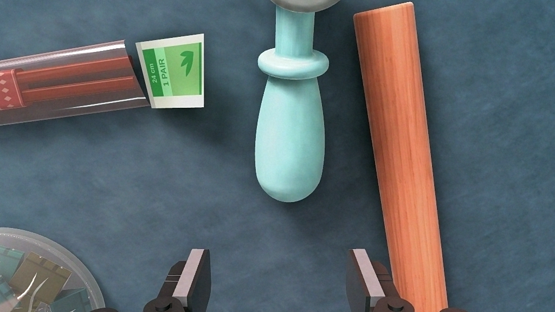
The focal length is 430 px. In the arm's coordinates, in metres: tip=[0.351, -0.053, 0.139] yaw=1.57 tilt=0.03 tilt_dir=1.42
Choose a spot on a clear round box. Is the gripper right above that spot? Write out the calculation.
Clear round box: pixel (51, 247)
Spot straight below the gripper: (276, 225)
Gap right in the picture ≈ -0.114 m
Gap up in the picture ≈ -0.006 m
Picture right, in the arm's axes = (cos(yaw), sin(yaw)) = (cos(1.57), sin(1.57)) = (0.001, 1.000)
Picture up, in the arm's axes = (-sin(yaw), cos(yaw)) = (-1.000, 0.001)
Move = gap right * picture right + gap up * picture up = -0.114 * (0.001, 1.000) + (-0.006) * (-1.000, 0.001) = (0.006, -0.114) m
Target = tip + move = (0.351, -0.053) + (0.006, -0.114) = (0.357, -0.167) m
Length of the move = sqrt(0.006^2 + (-0.114)^2) = 0.114 m
Lined up (within 0.02 m)? 0.114 >= 0.02, so no
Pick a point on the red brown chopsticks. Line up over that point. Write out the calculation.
Red brown chopsticks: pixel (89, 82)
Spot straight below the gripper: (276, 225)
Gap right in the picture ≈ -0.084 m
Gap up in the picture ≈ 0.076 m
Picture right, in the arm's axes = (cos(yaw), sin(yaw)) = (cos(1.57), sin(1.57)) = (0.001, 1.000)
Picture up, in the arm's axes = (-sin(yaw), cos(yaw)) = (-1.000, 0.001)
Move = gap right * picture right + gap up * picture up = -0.084 * (0.001, 1.000) + 0.076 * (-1.000, 0.001) = (-0.076, -0.084) m
Target = tip + move = (0.351, -0.053) + (-0.076, -0.084) = (0.275, -0.137) m
Length of the move = sqrt((-0.076)^2 + (-0.084)^2) = 0.113 m
Already lined up (within 0.02 m)? 0.113 >= 0.02, so no
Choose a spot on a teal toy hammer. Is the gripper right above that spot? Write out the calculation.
Teal toy hammer: pixel (297, 106)
Spot straight below the gripper: (276, 225)
Gap right in the picture ≈ 0.008 m
Gap up in the picture ≈ 0.069 m
Picture right, in the arm's axes = (cos(yaw), sin(yaw)) = (cos(1.57), sin(1.57)) = (0.001, 1.000)
Picture up, in the arm's axes = (-sin(yaw), cos(yaw)) = (-1.000, 0.001)
Move = gap right * picture right + gap up * picture up = 0.008 * (0.001, 1.000) + 0.069 * (-1.000, 0.001) = (-0.069, 0.008) m
Target = tip + move = (0.351, -0.053) + (-0.069, 0.008) = (0.282, -0.045) m
Length of the move = sqrt((-0.069)^2 + 0.008^2) = 0.069 m
Lined up (within 0.02 m)? 0.069 >= 0.02, so no
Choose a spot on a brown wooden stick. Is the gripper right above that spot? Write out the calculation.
Brown wooden stick: pixel (400, 113)
Spot straight below the gripper: (276, 225)
Gap right in the picture ≈ 0.052 m
Gap up in the picture ≈ 0.064 m
Picture right, in the arm's axes = (cos(yaw), sin(yaw)) = (cos(1.57), sin(1.57)) = (0.001, 1.000)
Picture up, in the arm's axes = (-sin(yaw), cos(yaw)) = (-1.000, 0.001)
Move = gap right * picture right + gap up * picture up = 0.052 * (0.001, 1.000) + 0.064 * (-1.000, 0.001) = (-0.064, 0.052) m
Target = tip + move = (0.351, -0.053) + (-0.064, 0.052) = (0.287, -0.001) m
Length of the move = sqrt((-0.064)^2 + 0.052^2) = 0.082 m
Lined up (within 0.02 m)? 0.082 >= 0.02, so no
